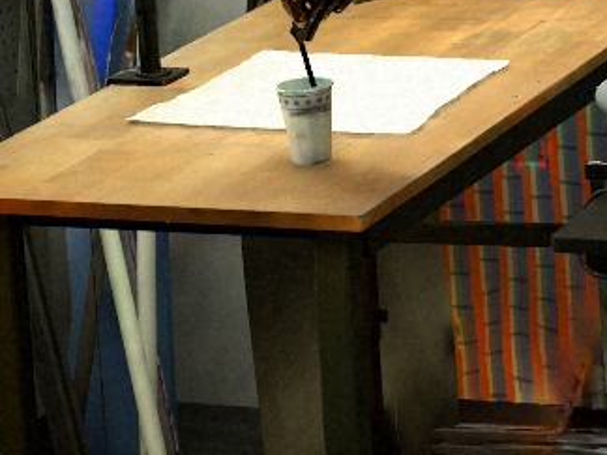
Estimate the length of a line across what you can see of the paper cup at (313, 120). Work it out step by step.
Real size ~ 5.8 cm
Opposite edges: (283, 120), (331, 120)
Size in pixels = 331 - 283 = 48 px
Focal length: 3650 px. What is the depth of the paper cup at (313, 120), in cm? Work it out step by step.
Depth = focal length * real size / size in pixels = 3650 * 5.8 / 48 = 441.0 cm
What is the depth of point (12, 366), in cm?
442.4
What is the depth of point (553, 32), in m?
4.988
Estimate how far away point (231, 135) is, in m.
4.533
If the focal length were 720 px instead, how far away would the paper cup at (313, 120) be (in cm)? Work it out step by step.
Depth = focal length * real size / size in pixels = 720 * 5.8 / 48 = 87.0 cm
